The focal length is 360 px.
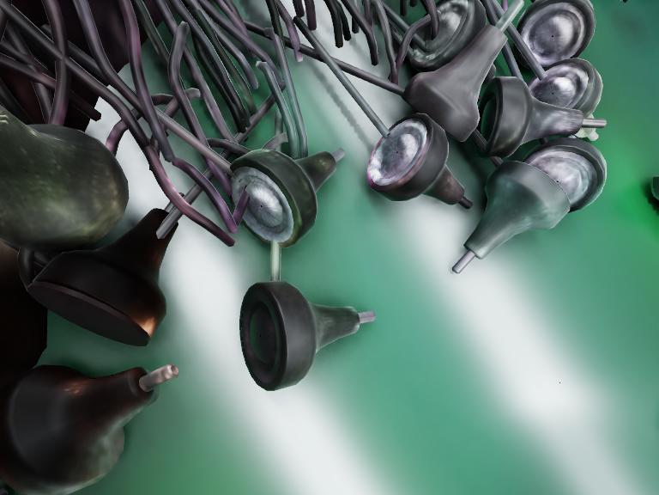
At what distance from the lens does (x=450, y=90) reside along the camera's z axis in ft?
0.350

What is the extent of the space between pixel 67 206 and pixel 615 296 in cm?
18.2

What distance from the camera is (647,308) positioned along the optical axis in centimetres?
14.7

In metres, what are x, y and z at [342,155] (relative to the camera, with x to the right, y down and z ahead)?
(0.004, -0.030, 0.116)

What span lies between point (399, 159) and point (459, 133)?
0.074 feet

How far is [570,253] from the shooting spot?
5.51 inches

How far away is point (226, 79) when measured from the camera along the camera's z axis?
98mm

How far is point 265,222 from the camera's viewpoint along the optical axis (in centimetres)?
9.7

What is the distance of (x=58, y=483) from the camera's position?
0.073 metres

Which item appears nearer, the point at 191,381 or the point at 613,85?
the point at 191,381

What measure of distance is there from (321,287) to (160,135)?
0.060 meters

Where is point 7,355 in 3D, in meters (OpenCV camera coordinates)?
(-0.073, 0.024, 0.081)

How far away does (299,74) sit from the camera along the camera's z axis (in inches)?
4.74

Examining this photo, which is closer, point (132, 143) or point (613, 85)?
point (132, 143)

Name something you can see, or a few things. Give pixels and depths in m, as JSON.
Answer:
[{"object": "dark flared cone", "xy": [290, 186], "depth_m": 0.085}]

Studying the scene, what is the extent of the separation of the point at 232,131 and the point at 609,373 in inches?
6.35

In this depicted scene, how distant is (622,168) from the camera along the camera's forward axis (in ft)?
0.512

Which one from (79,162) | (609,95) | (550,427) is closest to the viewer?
(79,162)
